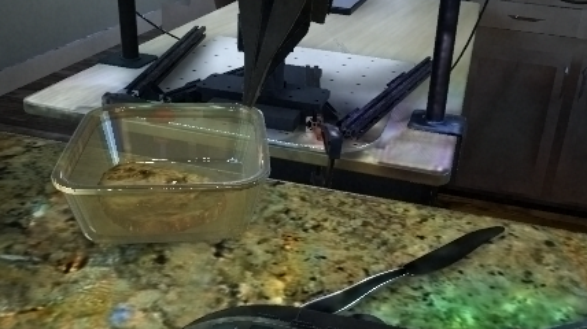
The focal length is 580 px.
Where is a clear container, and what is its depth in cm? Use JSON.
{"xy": [189, 140], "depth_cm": 57.2}
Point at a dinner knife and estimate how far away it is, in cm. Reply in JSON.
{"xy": [332, 302], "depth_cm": 40.0}
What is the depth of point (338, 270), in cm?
44.6
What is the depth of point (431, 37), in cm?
143.2
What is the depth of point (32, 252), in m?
0.438
